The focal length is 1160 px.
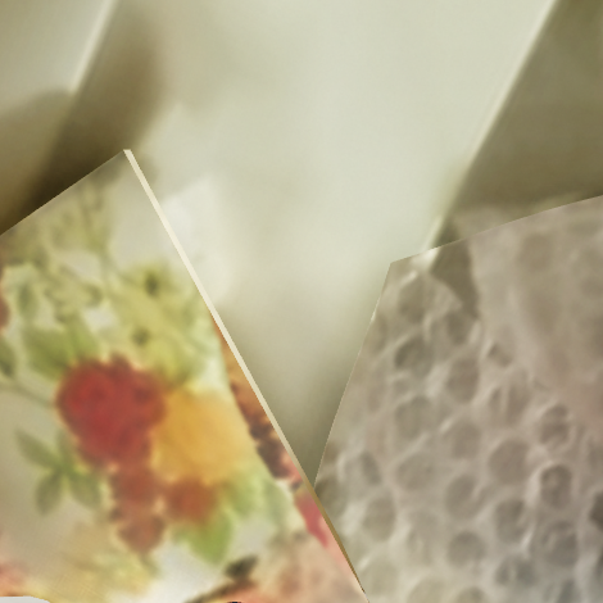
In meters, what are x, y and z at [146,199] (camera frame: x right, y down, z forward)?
(-0.021, -0.014, 0.155)

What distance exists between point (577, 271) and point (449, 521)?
41 mm

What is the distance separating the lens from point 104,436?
167mm

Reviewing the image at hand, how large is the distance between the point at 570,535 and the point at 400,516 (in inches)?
0.98

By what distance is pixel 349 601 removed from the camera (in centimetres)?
17.4

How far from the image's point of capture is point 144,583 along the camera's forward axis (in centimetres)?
17.6

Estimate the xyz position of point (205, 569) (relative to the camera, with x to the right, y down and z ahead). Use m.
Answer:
(-0.014, 0.040, 0.174)

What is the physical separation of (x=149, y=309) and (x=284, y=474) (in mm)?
31

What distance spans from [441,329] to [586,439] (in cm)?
2.6

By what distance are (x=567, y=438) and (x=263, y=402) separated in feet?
0.145

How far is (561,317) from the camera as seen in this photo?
165 millimetres

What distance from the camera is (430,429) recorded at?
0.170 metres

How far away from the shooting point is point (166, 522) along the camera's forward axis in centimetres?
17.2

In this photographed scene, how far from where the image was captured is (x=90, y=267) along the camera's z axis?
158mm

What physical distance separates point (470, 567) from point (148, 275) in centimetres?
6.4

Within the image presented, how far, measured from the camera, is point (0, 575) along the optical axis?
176 mm

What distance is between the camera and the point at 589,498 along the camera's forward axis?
166 millimetres

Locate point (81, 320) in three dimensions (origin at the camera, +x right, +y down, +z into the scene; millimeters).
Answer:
(-31, 3, 161)
